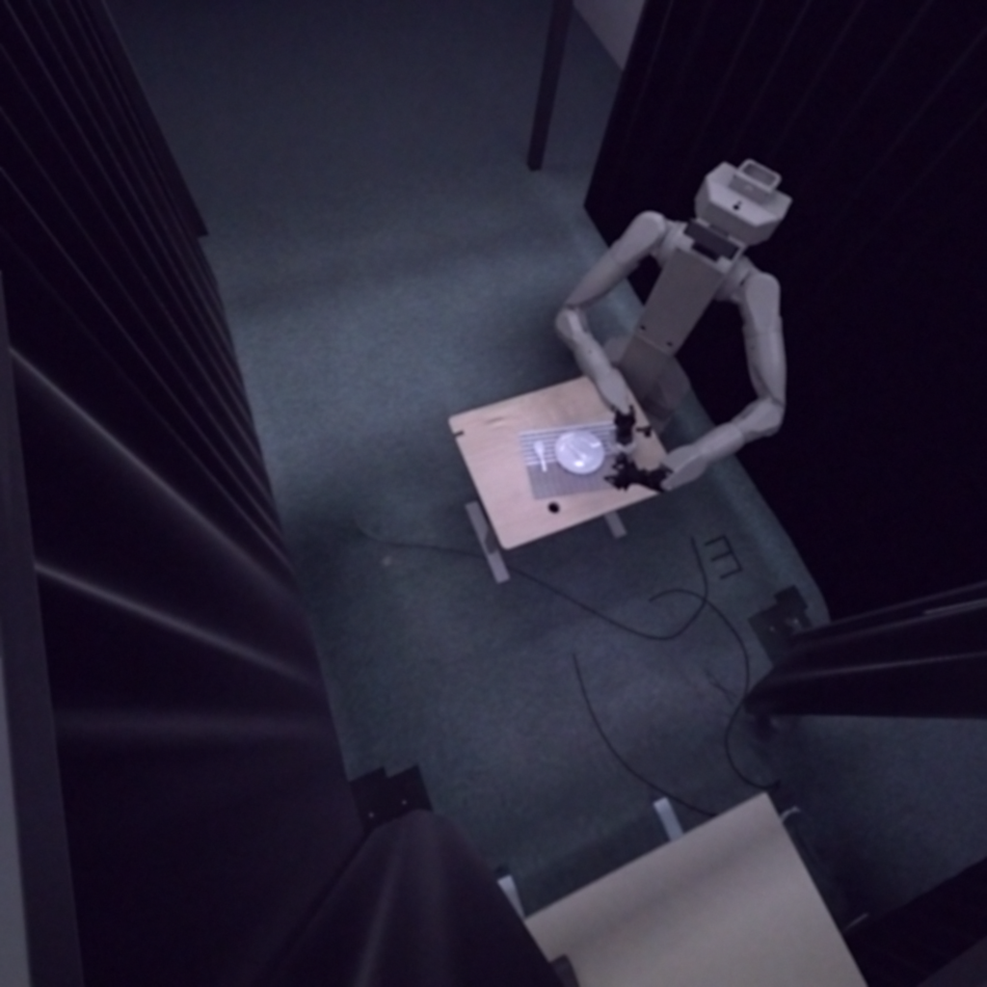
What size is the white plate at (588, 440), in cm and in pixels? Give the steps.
Physical span ≈ 20.2 cm
Edge pixels: (562, 434), (596, 468)
Span in pixels = √((596 - 562)² + (468 - 434)²) = 48 px
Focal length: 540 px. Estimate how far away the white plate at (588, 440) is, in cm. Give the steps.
Depth = focal length × physical span / span in pixels = 540 × 20.2 / 48 = 227.2 cm
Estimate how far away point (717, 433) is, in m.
1.869
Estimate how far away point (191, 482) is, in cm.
129.3
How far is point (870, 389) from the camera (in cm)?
199.6
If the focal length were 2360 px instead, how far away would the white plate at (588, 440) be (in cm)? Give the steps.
Depth = focal length × physical span / span in pixels = 2360 × 20.2 / 48 = 993.2 cm
